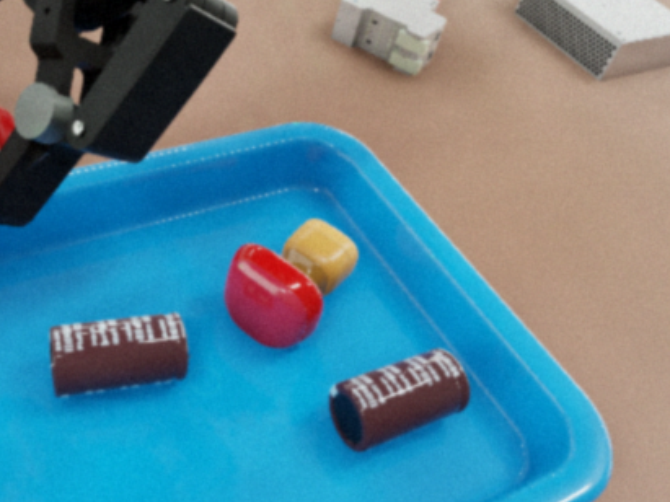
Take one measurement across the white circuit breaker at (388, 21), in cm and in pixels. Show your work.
True size ≈ 8.3 cm
Opposite edges: (340, 1), (436, 42)
Size in pixels = √((436 - 340)² + (42 - 1)²) = 104 px
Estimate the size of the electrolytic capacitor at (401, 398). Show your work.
True size ≈ 6.7 cm
Opposite edges: (332, 423), (465, 376)
Size in pixels = √((465 - 332)² + (423 - 376)²) = 141 px
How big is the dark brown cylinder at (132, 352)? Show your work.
True size ≈ 6.1 cm
Opposite edges: (50, 362), (187, 347)
Size in pixels = √((187 - 50)² + (362 - 347)²) = 138 px
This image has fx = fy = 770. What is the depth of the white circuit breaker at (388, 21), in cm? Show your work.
Distance from the camera = focal length × true size / size in pixels = 770 × 8.3 / 104 = 61.5 cm
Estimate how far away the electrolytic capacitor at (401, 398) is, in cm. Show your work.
Distance from the camera = focal length × true size / size in pixels = 770 × 6.7 / 141 = 36.6 cm
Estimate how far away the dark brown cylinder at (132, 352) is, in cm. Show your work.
Distance from the camera = focal length × true size / size in pixels = 770 × 6.1 / 138 = 34.0 cm
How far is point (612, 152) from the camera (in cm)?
58.2
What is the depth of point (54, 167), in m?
0.25
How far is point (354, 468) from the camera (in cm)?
35.7
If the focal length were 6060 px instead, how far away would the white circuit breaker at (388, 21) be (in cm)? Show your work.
Distance from the camera = focal length × true size / size in pixels = 6060 × 8.3 / 104 = 483.6 cm
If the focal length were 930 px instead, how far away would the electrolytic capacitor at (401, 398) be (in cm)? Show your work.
Distance from the camera = focal length × true size / size in pixels = 930 × 6.7 / 141 = 44.2 cm
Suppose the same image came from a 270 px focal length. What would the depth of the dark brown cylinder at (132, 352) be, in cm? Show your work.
Distance from the camera = focal length × true size / size in pixels = 270 × 6.1 / 138 = 11.9 cm
